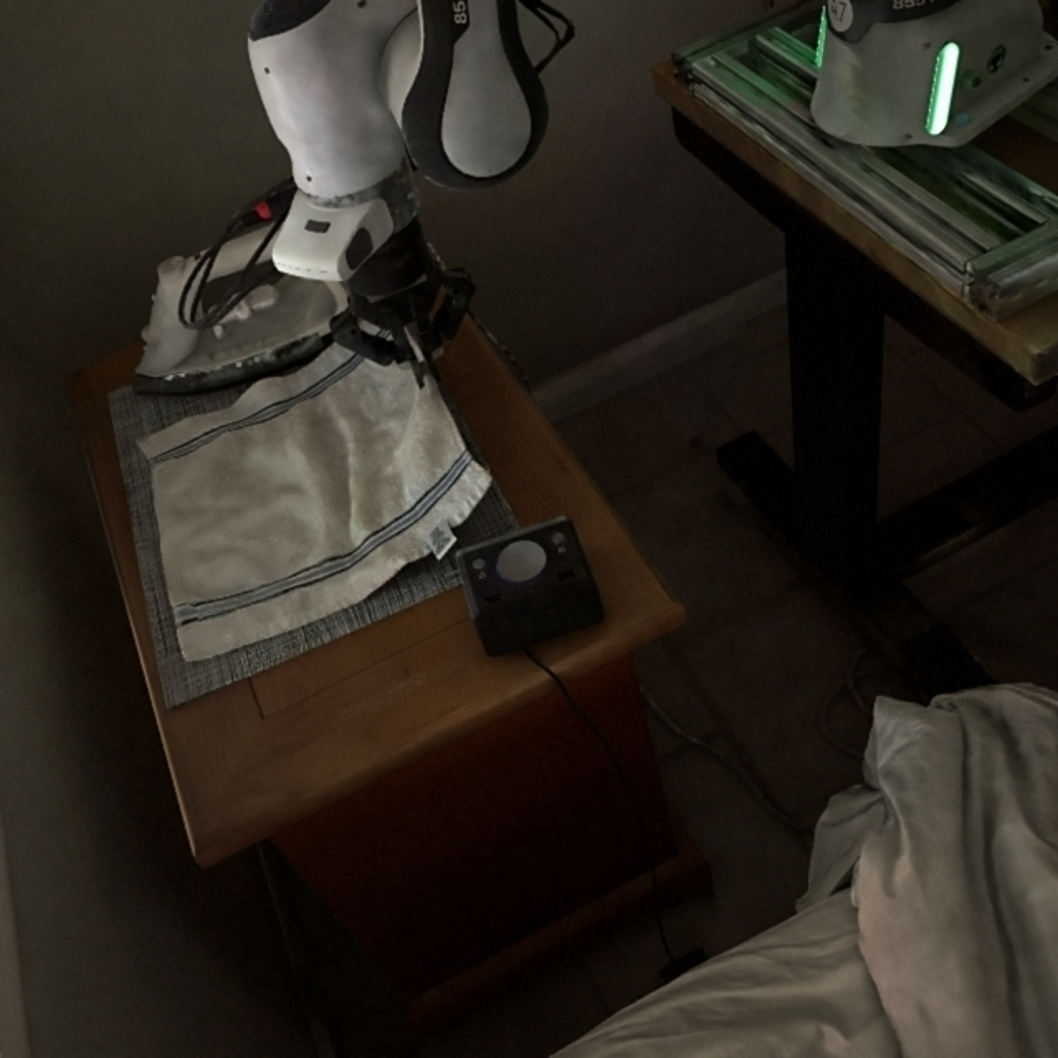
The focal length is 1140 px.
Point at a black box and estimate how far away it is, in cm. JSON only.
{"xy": [513, 600], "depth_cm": 86.7}
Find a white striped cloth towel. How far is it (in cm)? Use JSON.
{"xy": [296, 493], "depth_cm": 106.7}
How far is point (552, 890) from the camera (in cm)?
124.0
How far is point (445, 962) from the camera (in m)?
1.25
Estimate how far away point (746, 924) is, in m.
1.36
